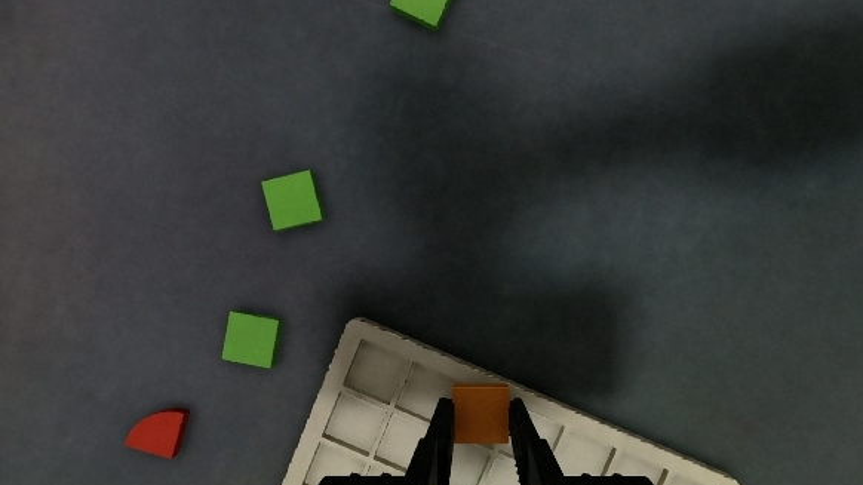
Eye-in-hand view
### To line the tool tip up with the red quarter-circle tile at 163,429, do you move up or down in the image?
Down.

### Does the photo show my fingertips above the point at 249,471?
Yes.

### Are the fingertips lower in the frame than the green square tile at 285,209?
Yes.

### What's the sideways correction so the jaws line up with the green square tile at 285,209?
102 mm left.

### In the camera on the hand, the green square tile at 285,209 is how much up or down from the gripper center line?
98 mm up.

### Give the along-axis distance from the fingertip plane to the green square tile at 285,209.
22 mm.

